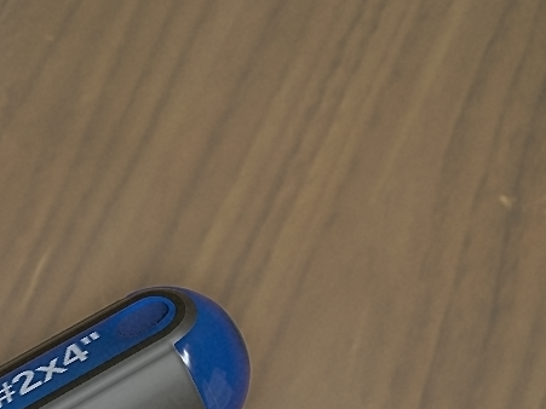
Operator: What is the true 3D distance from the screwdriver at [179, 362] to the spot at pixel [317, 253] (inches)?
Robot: 2.5
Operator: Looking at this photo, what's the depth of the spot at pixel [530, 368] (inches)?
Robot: 12.7
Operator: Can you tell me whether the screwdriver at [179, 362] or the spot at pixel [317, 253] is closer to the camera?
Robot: screwdriver at [179, 362]
